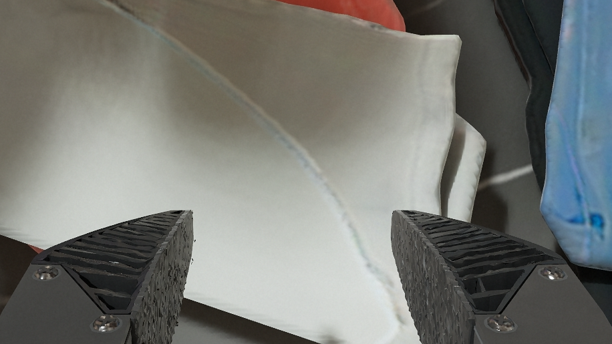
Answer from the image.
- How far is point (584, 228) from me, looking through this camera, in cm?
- 33.3 cm.
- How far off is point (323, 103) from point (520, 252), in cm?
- 15.6 cm.
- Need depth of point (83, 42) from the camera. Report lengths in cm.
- 32.5 cm.
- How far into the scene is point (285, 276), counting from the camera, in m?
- 0.301 m.
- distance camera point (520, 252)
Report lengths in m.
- 0.161 m.
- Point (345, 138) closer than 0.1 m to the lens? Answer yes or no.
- No.
